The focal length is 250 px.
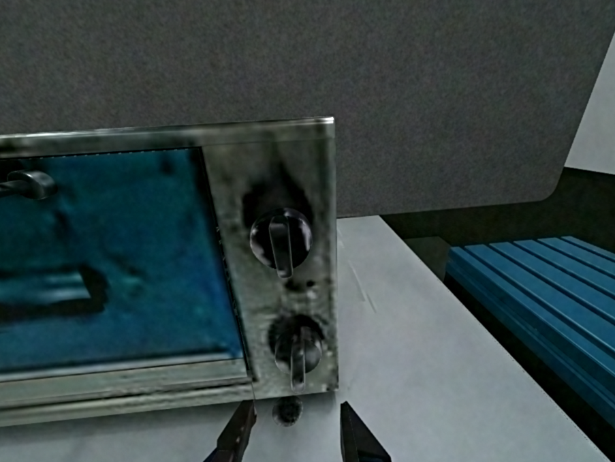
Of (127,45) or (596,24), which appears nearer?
(127,45)

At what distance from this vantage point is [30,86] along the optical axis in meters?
0.442

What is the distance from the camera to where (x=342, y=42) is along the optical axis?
44.6cm

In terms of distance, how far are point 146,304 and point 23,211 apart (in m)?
0.075

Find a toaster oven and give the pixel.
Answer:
[98, 244]

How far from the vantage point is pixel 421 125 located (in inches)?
19.99

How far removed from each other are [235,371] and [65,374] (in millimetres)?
114

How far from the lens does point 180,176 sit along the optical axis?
0.129 meters

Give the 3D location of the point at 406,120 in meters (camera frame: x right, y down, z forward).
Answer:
(0.201, -0.219, 0.502)

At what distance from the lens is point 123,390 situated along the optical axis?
178mm

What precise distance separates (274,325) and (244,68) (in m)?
0.458

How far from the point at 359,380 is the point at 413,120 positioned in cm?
48.9

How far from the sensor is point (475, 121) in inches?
20.15

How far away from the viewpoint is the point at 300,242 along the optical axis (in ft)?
0.439

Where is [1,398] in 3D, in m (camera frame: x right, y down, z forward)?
(-0.211, 0.117, 0.172)

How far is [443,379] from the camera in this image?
20.3 centimetres

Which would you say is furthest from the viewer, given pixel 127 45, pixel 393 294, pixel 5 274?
pixel 127 45

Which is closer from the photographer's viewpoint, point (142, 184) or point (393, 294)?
point (142, 184)
